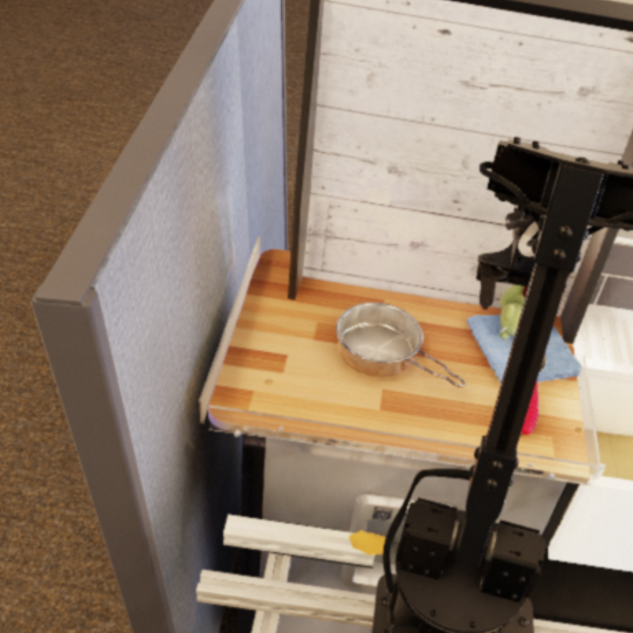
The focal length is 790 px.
the spot at (295, 78) or the silver metal pot seen at (380, 333) nearer to camera
a) the silver metal pot seen at (380, 333) b) the spot at (295, 78)
Answer: a
At what distance from the camera does the spot at (296, 67) appear?
a) 182.0 cm b) 260.6 cm c) 373.1 cm d) 127.2 cm
Answer: b
Tell me the distance between the silver metal pot seen at (380, 333) and the spot at (362, 491).
a) 17.9 cm b) 28.9 cm c) 11.1 cm d) 46.7 cm
Answer: a
distance from camera to the spot at (362, 491)?
a) 44.4 cm b) 85.9 cm c) 11.9 cm d) 23.0 cm
Answer: b
From this vantage point, how far off is the spot at (181, 139)?
a) 135.3 cm b) 73.7 cm
Answer: b
